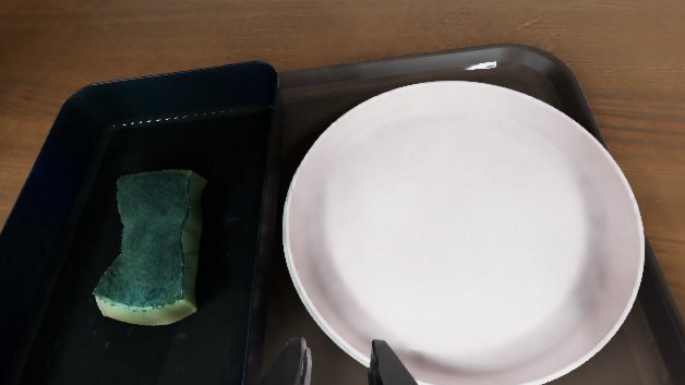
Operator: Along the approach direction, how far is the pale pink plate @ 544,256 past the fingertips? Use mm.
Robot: 106 millimetres
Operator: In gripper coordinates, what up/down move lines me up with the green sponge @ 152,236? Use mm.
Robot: down 44 millimetres
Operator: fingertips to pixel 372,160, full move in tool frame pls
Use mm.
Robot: right 21 millimetres, up 2 millimetres, forward 171 millimetres
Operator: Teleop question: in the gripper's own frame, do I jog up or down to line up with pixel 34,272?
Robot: down
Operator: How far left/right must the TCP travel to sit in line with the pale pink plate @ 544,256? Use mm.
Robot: right 111 millimetres
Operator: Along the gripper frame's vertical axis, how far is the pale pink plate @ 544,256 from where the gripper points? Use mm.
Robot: down 33 millimetres
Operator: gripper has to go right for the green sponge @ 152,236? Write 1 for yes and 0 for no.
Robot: 0
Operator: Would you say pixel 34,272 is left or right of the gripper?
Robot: left
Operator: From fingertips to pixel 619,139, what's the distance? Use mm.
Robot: 260 millimetres
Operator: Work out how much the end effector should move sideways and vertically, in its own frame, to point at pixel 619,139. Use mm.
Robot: right 188 millimetres, up 16 millimetres
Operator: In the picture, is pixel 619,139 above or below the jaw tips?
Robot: above
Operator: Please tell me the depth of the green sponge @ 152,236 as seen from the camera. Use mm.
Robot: 244 millimetres
